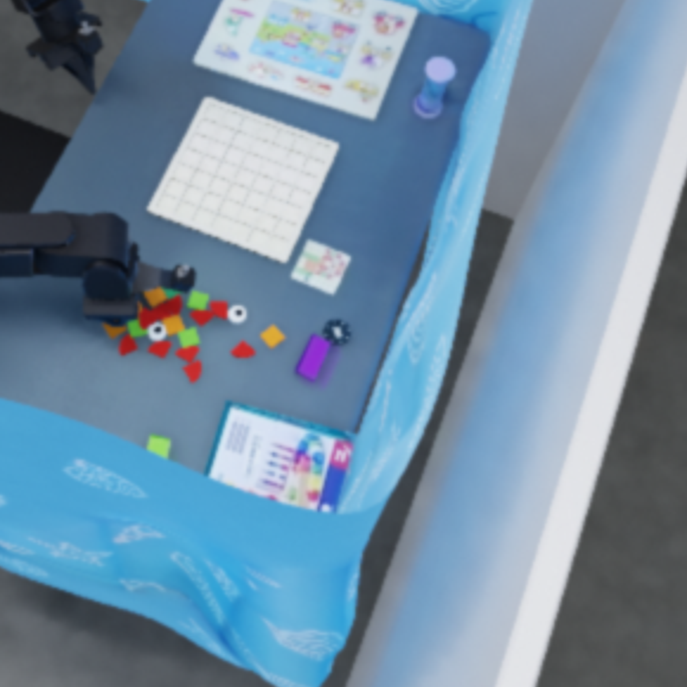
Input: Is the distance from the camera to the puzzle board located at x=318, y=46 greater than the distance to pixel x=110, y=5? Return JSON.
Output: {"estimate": false}
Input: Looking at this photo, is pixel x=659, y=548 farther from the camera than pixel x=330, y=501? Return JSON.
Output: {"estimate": true}
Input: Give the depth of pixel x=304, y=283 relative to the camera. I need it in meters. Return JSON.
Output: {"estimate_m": 1.53}
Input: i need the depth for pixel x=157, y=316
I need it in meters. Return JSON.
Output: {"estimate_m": 1.48}
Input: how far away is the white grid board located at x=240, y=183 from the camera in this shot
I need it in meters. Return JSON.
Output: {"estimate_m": 1.58}
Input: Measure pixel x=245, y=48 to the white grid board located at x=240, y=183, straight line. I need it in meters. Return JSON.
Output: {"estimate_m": 0.24}
